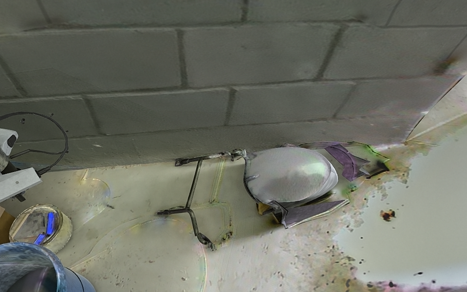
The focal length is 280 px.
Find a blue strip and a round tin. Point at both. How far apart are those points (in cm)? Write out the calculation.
Blue strip: at (51, 227), depth ≈ 88.7 cm
Round tin: at (53, 246), depth ≈ 90.2 cm
Difference in the image plane ≈ 6.6 cm
Depth difference = 90.2 - 88.7 = 1.5 cm
Straight-line distance = √(difference in the image plane² + depth difference²) = √(6.6² + 1.5²) = 6.8 cm
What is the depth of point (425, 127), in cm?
139.5
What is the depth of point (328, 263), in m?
0.983
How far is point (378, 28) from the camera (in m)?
0.769
